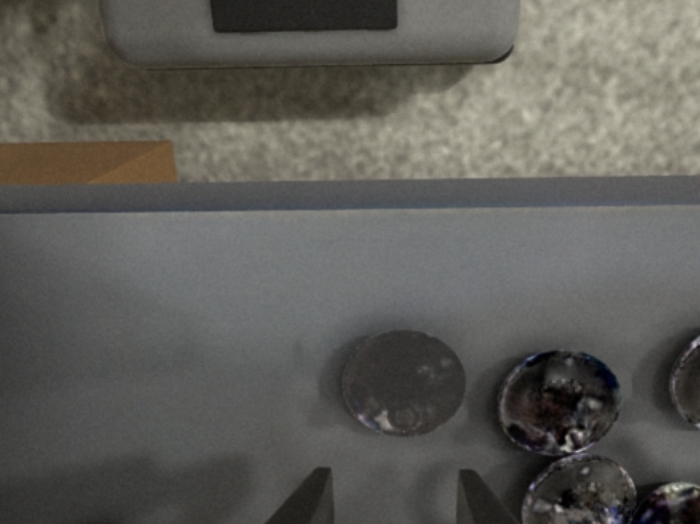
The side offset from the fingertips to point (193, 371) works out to 0.052 meters left.
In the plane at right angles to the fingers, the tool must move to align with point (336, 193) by 0.015 meters left and 0.042 meters up.
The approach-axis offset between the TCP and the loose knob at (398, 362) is 0.036 meters.
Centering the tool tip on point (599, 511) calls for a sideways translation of 0.050 meters right.
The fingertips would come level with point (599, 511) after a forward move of 0.028 meters.
